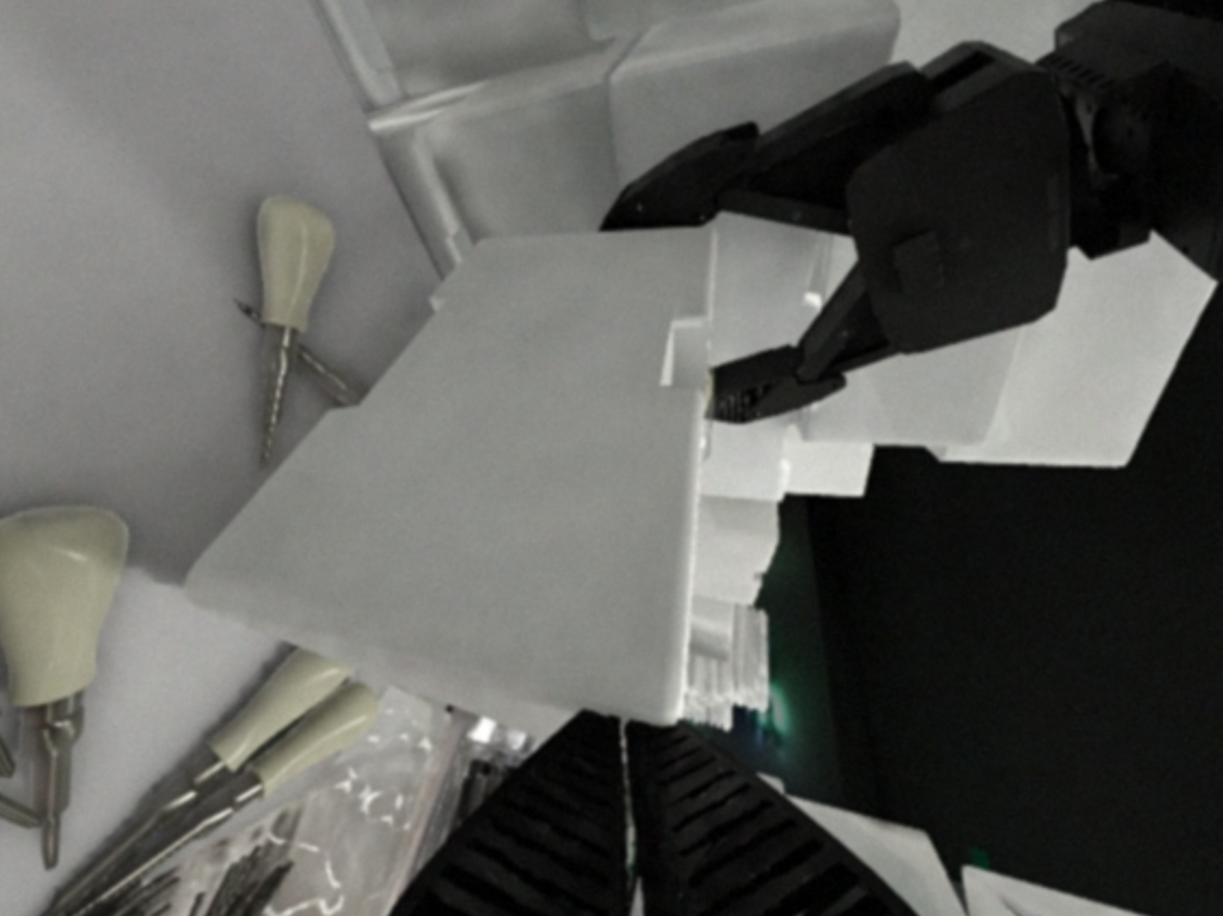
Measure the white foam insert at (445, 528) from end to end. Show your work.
True size ≈ 16.6 cm
Edges: (428, 697), (475, 244)
Size in pixels = sqrt((475 - 428)^2 + (697 - 244)^2) = 455 px
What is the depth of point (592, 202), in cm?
22.7
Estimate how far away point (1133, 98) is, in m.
0.10
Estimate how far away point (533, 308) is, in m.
0.14
